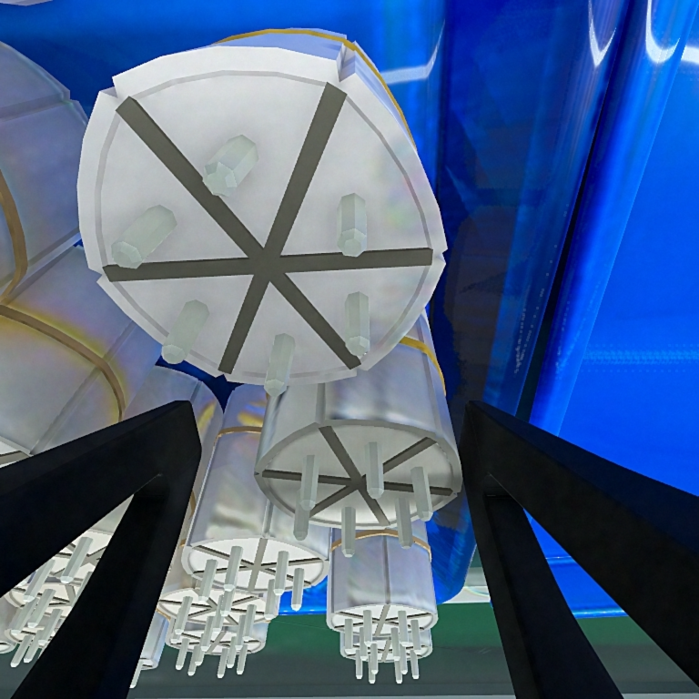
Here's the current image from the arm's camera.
Depth-wise, along the approach, the surface at (562, 89) lies in front of the fingers by 10 mm.
Relative to the end effector, the surface at (562, 89) falls on the right.
Relative to where the jaws point in the wrist view, the surface at (524, 354) is 6 mm up.
Relative to my fingers, the surface at (524, 354) is on my right.
The approach depth from the fingertips to the surface at (383, 45) is about 32 mm.
The axial distance from the jaws to the surface at (524, 354) is 20 mm.
